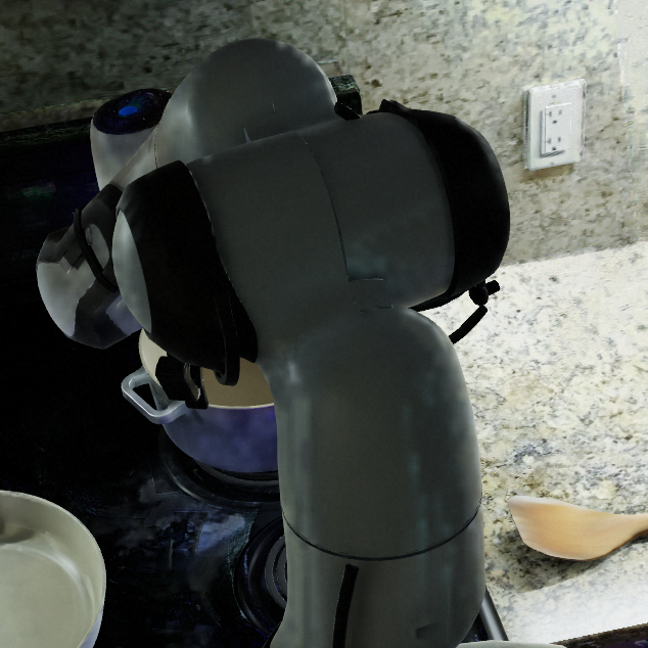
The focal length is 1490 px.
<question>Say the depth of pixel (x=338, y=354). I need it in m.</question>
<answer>about 0.74m</answer>
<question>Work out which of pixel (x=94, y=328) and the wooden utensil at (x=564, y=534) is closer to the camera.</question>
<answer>pixel (x=94, y=328)</answer>
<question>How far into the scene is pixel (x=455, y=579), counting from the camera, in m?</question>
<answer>about 0.79m</answer>
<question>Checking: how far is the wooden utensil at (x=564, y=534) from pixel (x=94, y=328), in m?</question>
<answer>about 0.64m</answer>
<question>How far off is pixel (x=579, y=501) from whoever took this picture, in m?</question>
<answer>about 1.61m</answer>
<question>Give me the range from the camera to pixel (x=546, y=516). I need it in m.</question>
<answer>about 1.57m</answer>
